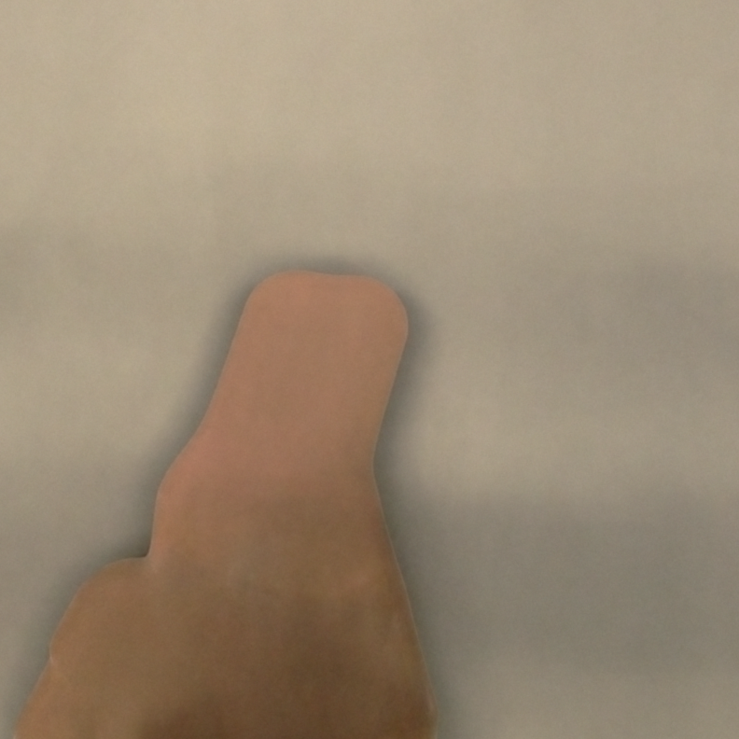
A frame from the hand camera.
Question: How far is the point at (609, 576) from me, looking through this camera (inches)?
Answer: About 7.8 in.

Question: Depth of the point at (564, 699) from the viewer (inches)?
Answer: About 7.7 in.

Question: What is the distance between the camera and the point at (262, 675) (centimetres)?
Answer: About 15.8 cm.

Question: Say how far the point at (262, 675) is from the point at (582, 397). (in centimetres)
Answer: About 9.7 cm.

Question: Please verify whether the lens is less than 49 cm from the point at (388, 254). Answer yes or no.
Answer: Yes.

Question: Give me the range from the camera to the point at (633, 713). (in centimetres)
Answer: About 19.6 cm.

